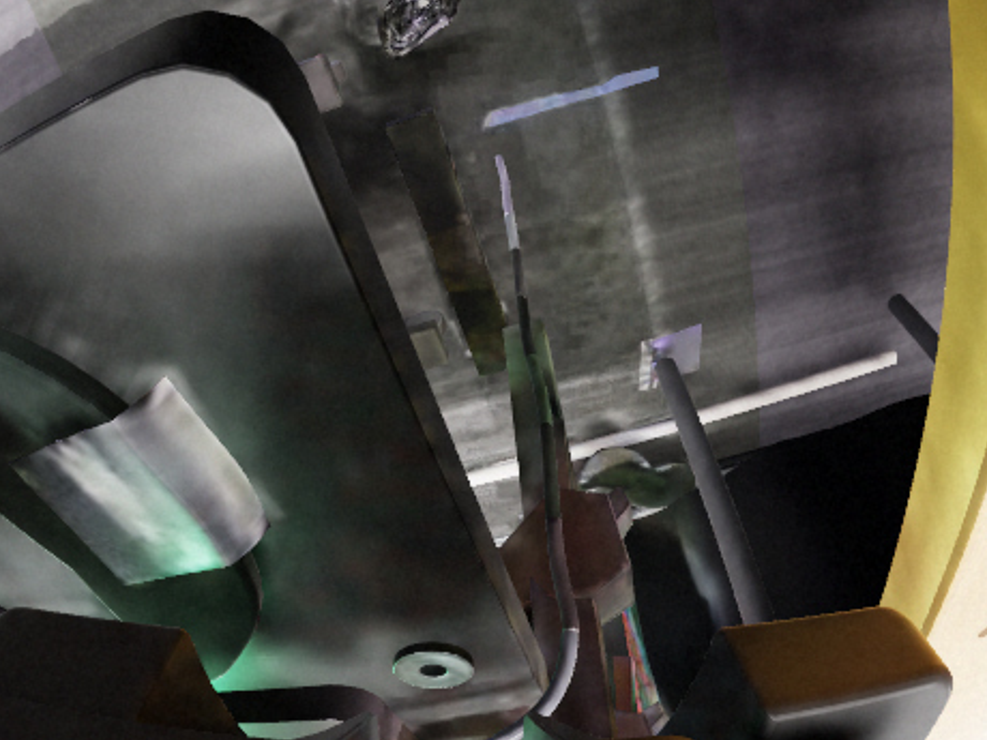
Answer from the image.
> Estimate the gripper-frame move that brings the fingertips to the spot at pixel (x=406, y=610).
1.0 cm to the left, 2.8 cm up, 1.2 cm forward
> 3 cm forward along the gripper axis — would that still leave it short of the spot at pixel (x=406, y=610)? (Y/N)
N
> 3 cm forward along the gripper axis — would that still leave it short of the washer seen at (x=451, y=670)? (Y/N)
N
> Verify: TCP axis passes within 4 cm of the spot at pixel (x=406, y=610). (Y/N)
Y
